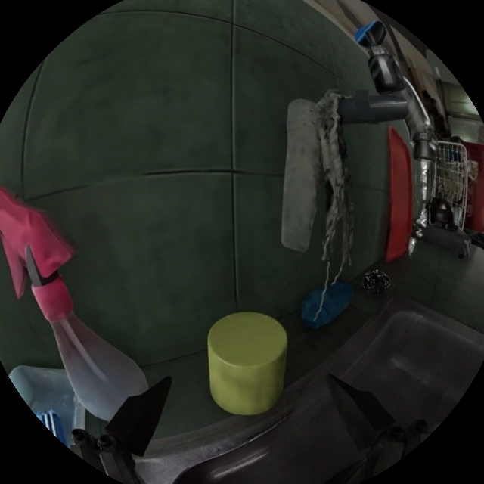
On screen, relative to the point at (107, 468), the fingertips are higher.
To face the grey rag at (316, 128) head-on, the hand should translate 2.4 in to the right and 7.3 in up.
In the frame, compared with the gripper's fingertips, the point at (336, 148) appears higher.
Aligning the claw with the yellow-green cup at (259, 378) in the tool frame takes 0.3 in to the right and 0.5 in down.
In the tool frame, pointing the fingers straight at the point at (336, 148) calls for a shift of 2.9 in to the right and 6.5 in up.
